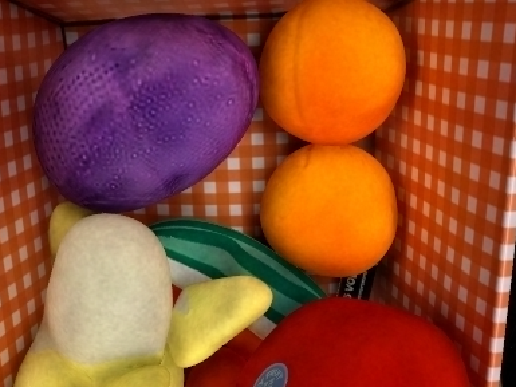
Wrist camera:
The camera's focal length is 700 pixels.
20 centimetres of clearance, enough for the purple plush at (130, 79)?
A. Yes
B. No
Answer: A.
